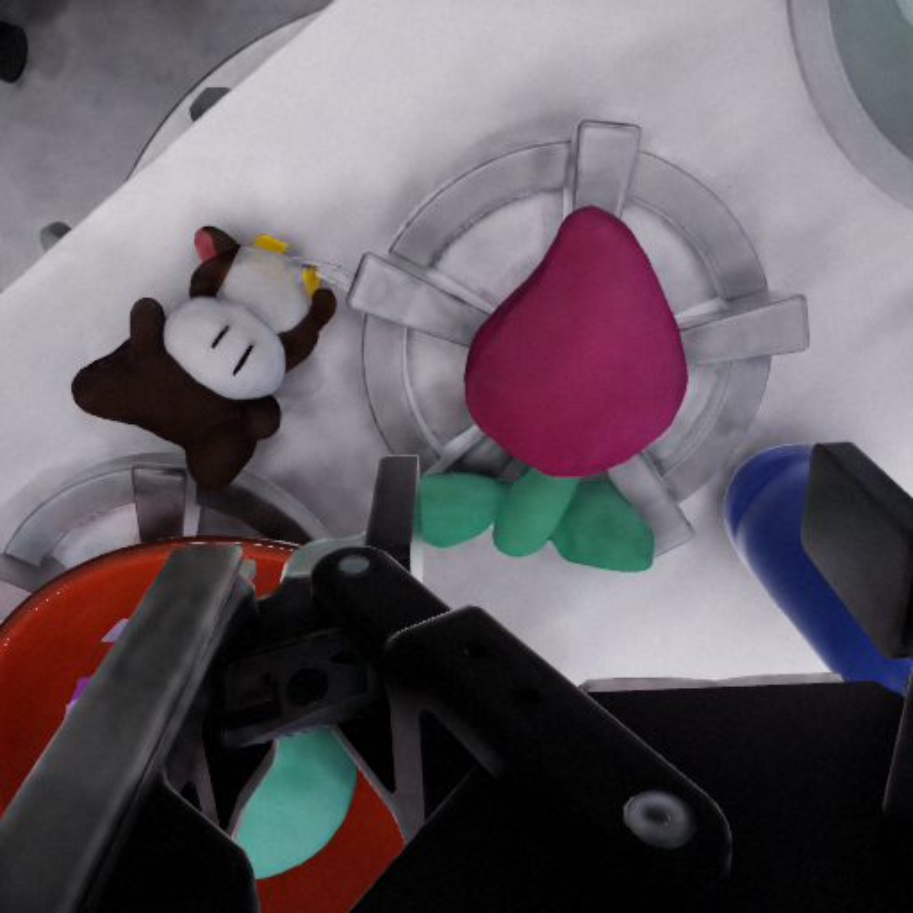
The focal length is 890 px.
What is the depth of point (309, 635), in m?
0.115
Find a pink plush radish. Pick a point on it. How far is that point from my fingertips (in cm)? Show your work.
Where the fingertips would meet: at (606, 476), depth ≈ 17.2 cm
Pink plush radish: at (550, 405), depth ≈ 23.2 cm
Forward = object depth − fingertip depth = 23.2 − 17.2 = 6.0 cm
Right of the fingertips ≈ -0.5 cm
Down from the fingertips ≈ -1.7 cm
Total distance = √(forward² + right² + down²) = √(6.0² + (-0.5)² + (-1.7)²) = 6.3 cm
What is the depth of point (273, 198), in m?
0.272
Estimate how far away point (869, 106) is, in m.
0.297
